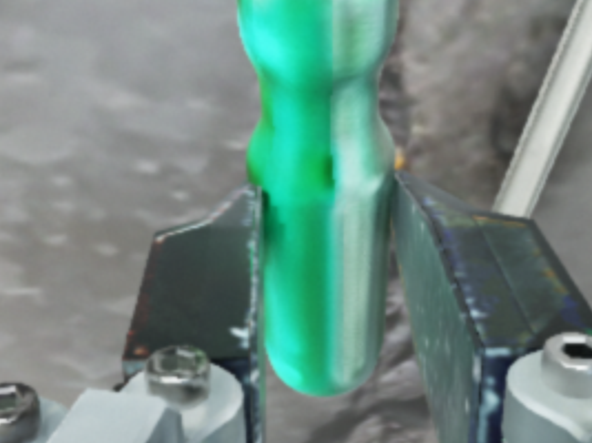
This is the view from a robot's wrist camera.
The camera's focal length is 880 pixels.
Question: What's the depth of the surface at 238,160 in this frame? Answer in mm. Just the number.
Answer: 207

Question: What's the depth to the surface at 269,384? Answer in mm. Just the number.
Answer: 274

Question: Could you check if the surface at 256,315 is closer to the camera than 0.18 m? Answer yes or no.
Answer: yes

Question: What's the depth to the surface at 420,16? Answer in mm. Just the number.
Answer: 185

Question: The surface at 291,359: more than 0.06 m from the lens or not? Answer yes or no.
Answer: yes

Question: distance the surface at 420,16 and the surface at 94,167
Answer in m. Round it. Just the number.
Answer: 0.08

